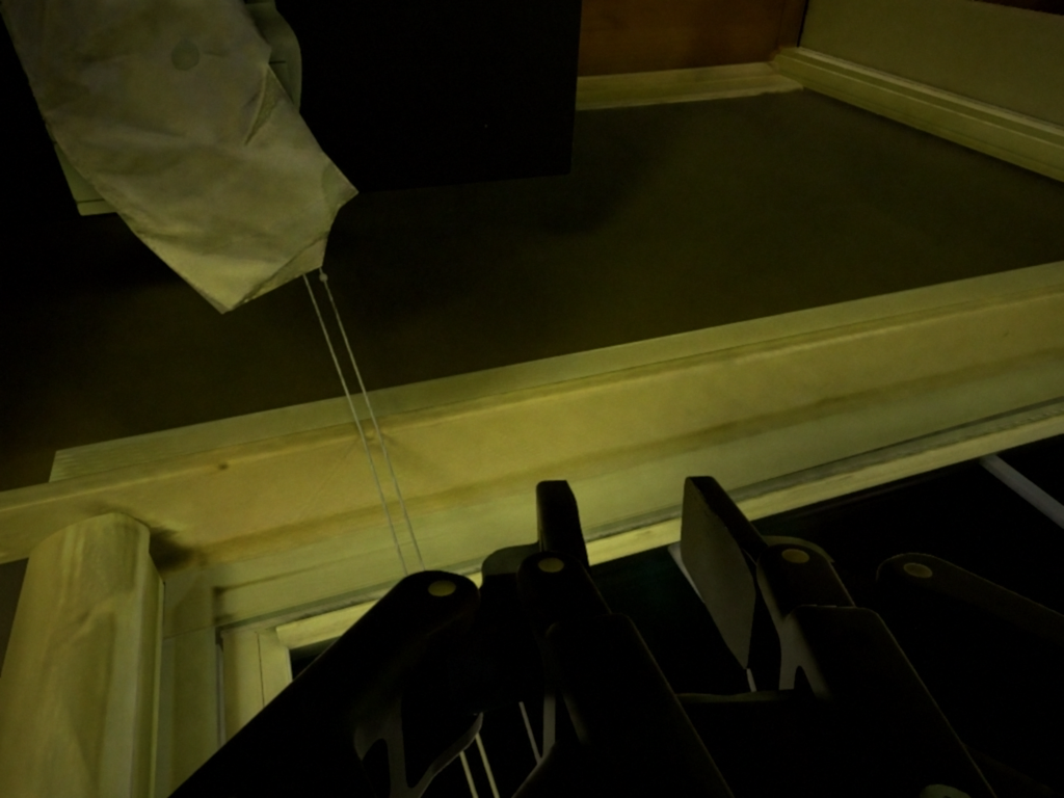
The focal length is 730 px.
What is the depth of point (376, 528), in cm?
46.9
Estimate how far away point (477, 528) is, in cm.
46.8
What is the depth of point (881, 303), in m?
0.61
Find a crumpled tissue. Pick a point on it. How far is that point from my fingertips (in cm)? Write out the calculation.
Where the fingertips would meet: pixel (624, 516), depth ≈ 17.1 cm
Crumpled tissue: pixel (160, 129), depth ≈ 33.8 cm
Forward = object depth - fingertip depth = 33.8 - 17.1 = 16.7 cm
Right of the fingertips ≈ -19.5 cm
Down from the fingertips ≈ -15.3 cm
Distance = √(forward² + right² + down²) = √(16.7² + (-19.5)² + (-15.3)²) = 29.9 cm
